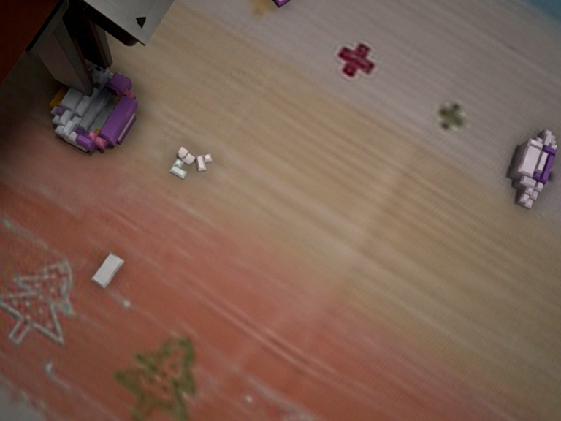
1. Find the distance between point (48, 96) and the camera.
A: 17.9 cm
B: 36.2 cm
B
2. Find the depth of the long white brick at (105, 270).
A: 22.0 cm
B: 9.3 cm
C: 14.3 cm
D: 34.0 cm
D
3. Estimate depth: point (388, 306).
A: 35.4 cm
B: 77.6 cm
A
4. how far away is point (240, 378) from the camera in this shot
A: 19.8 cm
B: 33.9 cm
B
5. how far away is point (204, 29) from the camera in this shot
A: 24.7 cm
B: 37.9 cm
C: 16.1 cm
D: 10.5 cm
B
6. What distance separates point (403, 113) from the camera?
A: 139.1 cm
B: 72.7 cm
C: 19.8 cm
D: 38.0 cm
D
